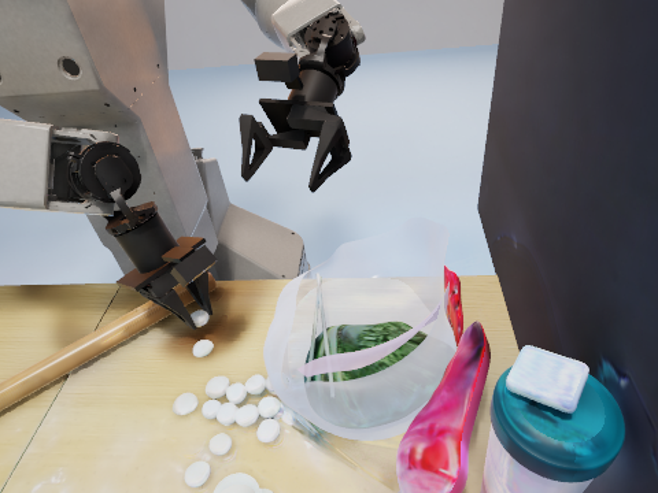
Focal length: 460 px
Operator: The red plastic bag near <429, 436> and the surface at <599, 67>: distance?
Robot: I'd say 33.5cm.
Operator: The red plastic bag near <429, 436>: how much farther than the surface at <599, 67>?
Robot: 10.0cm.
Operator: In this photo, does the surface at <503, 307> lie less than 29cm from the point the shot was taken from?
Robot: no
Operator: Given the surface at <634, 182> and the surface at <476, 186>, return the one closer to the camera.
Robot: The surface at <634, 182>, by the look of it.
